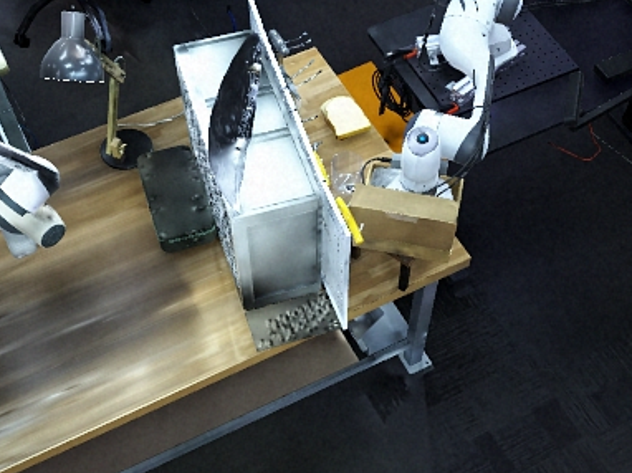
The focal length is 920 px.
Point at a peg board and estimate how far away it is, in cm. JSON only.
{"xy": [277, 255], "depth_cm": 222.7}
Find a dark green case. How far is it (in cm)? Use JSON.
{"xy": [184, 210], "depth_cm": 245.1}
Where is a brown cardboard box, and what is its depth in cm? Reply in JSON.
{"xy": [407, 222], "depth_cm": 207.6}
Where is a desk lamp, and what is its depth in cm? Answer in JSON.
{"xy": [114, 148], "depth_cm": 255.1}
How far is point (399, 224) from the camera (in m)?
2.102
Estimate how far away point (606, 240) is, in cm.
342.2
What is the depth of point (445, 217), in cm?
201.1
